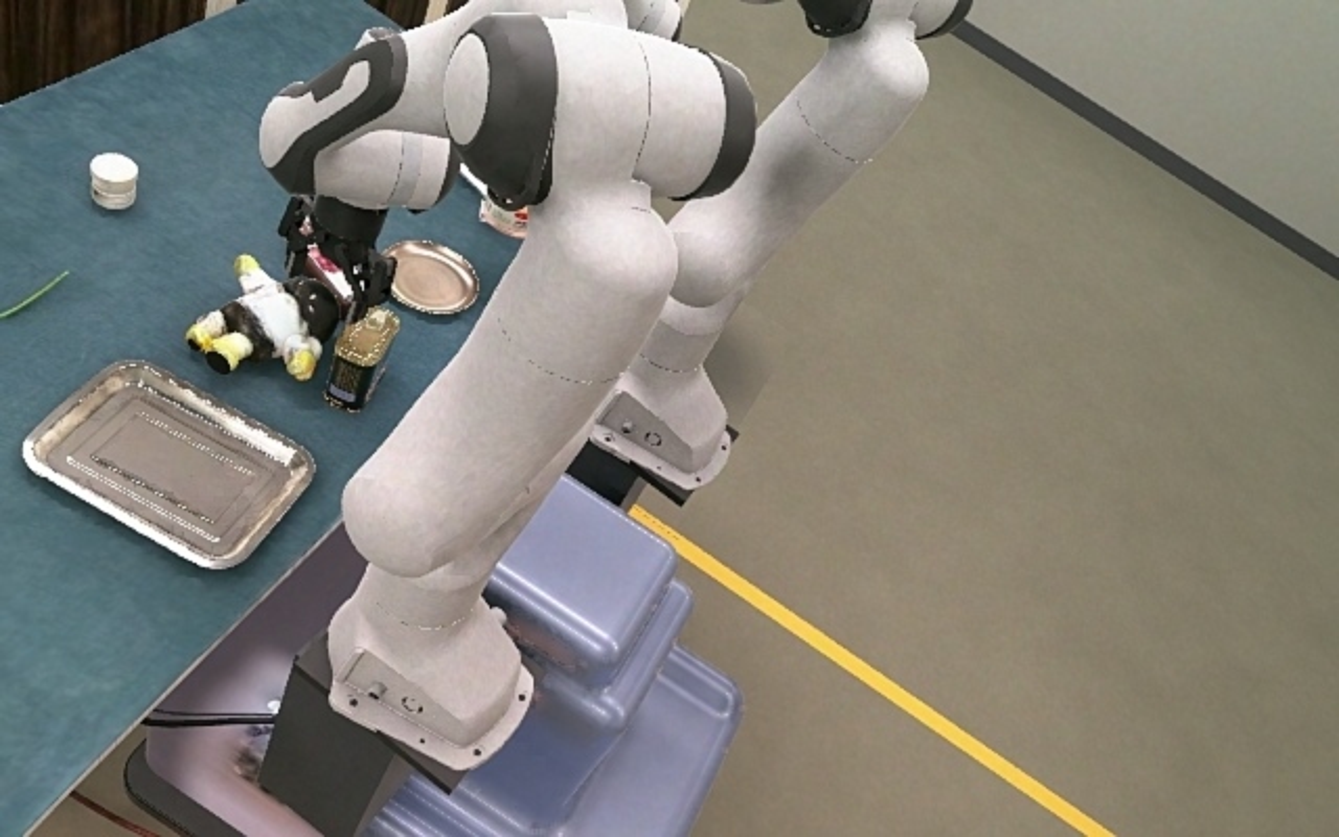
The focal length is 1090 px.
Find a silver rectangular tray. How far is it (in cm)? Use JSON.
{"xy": [126, 457], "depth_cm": 117.2}
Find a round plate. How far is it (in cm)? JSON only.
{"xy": [417, 273], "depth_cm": 152.0}
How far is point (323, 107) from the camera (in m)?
0.92
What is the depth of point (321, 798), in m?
1.27
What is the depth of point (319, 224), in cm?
120.4
